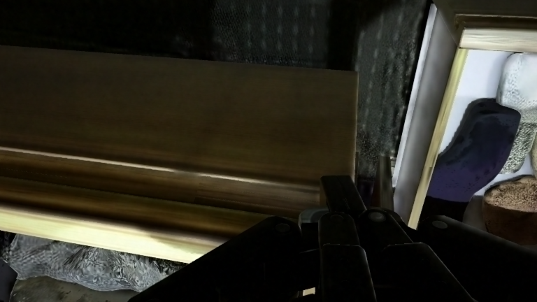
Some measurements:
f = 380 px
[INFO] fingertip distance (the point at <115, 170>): 0.120 metres
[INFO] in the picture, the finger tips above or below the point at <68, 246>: above
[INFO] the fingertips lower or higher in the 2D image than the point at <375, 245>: higher
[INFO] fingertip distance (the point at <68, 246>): 0.356 metres
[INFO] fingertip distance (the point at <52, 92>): 0.231 metres
